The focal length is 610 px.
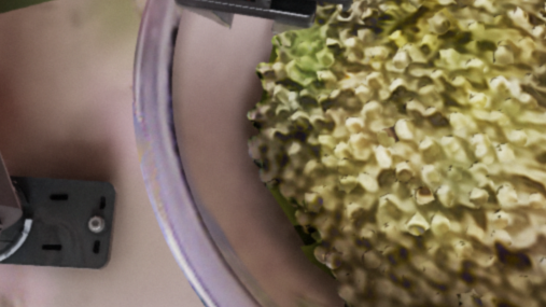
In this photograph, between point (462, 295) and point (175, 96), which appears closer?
point (175, 96)

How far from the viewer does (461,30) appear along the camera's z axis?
0.491 m

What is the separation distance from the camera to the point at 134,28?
55.6 centimetres

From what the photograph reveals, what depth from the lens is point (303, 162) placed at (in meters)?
0.473

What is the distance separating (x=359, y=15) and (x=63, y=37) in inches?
10.54

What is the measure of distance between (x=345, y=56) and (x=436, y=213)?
13.8cm

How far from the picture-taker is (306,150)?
0.474 meters

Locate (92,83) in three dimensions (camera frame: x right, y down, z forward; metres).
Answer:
(-0.163, -0.063, 0.539)

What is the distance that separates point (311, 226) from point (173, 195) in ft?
0.441

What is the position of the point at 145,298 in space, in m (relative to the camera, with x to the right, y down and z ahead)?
(-0.103, 0.118, 0.496)

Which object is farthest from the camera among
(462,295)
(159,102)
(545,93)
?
(545,93)

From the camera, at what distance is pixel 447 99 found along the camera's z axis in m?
0.469

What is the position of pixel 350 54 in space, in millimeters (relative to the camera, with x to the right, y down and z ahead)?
(60, -78, 481)

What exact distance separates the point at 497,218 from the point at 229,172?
19.9 centimetres

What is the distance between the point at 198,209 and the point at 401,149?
17.0 centimetres

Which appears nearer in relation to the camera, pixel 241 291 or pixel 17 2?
pixel 241 291

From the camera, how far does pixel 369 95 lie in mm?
470

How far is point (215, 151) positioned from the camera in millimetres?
468

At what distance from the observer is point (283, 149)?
0.478 m

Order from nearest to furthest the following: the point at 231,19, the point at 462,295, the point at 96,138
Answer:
the point at 231,19, the point at 462,295, the point at 96,138

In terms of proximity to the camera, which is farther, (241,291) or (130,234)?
(130,234)

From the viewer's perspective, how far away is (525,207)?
467 mm

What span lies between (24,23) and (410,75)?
34.9cm
